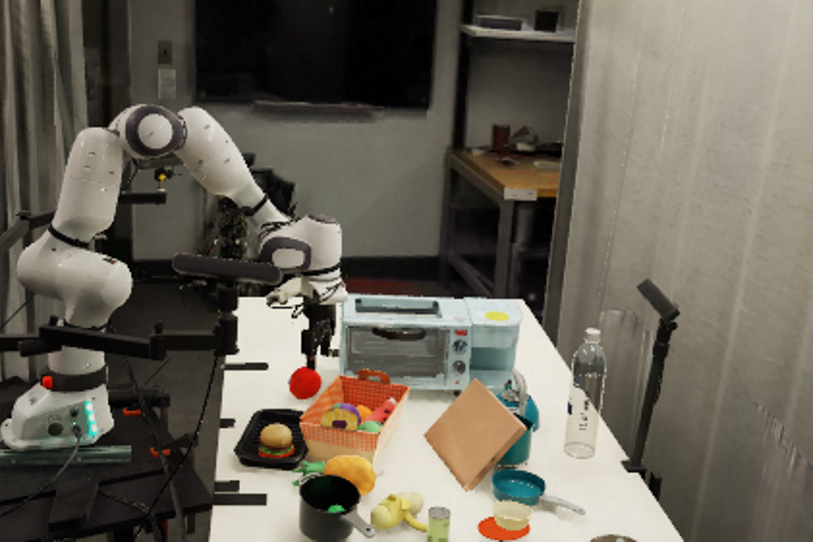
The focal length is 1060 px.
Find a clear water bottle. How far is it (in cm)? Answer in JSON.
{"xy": [578, 429], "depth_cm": 234.2}
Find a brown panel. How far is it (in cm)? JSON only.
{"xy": [468, 438], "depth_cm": 230.3}
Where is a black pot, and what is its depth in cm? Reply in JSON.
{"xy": [336, 488], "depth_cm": 205.9}
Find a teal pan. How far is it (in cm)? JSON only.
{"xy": [535, 487], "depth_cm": 223.1}
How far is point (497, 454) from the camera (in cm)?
220.7
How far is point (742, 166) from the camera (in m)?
2.77
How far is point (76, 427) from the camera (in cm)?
214.0
